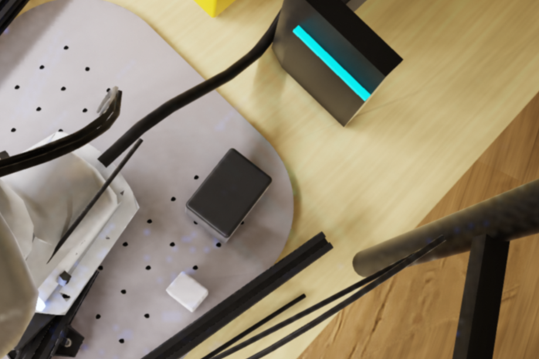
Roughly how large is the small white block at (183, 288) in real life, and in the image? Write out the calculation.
Real size ~ 4.0 cm
Edge pixels: (173, 280), (201, 302)
Size in the image = sqrt((201 - 173)**2 + (302 - 280)**2) = 36 px
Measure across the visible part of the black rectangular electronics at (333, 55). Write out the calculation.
Real size ~ 14.9 cm
Edge pixels: (282, 6), (374, 93)
Size in the image = sqrt((374 - 282)**2 + (93 - 6)**2) = 127 px
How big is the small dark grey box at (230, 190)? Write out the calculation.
Real size ~ 10.0 cm
Edge pixels: (202, 227), (252, 163)
Size in the image = sqrt((252 - 202)**2 + (227 - 163)**2) = 81 px
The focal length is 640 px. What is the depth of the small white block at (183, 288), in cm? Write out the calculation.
Distance from the camera = focal length * real size / size in the image = 640 * 4.0 / 36 = 71.1 cm
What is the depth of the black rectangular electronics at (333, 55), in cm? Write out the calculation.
Distance from the camera = focal length * real size / size in the image = 640 * 14.9 / 127 = 75.1 cm
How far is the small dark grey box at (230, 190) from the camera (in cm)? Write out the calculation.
Distance from the camera = focal length * real size / size in the image = 640 * 10.0 / 81 = 79.0 cm
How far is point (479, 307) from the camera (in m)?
0.46
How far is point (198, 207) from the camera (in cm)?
74.7
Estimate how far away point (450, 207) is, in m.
1.81
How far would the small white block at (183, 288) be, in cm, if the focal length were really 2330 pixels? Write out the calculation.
Distance from the camera = focal length * real size / size in the image = 2330 * 4.0 / 36 = 258.9 cm
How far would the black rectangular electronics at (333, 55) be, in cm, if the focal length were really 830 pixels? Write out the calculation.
Distance from the camera = focal length * real size / size in the image = 830 * 14.9 / 127 = 97.4 cm
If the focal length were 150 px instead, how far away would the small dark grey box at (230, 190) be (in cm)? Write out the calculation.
Distance from the camera = focal length * real size / size in the image = 150 * 10.0 / 81 = 18.5 cm
